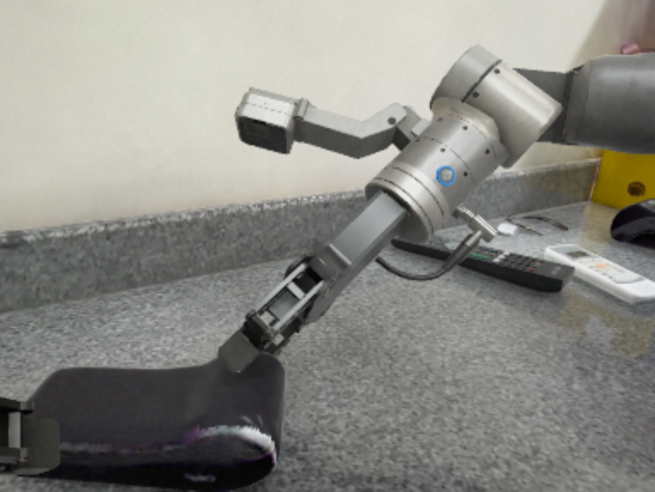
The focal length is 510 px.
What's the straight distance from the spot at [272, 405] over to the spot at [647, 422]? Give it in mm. About 283 mm.
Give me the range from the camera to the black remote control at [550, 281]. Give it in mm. 559 mm.
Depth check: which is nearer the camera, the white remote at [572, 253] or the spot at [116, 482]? The spot at [116, 482] is nearer.
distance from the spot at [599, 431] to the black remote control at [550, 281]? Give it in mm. Around 214 mm, point to point.
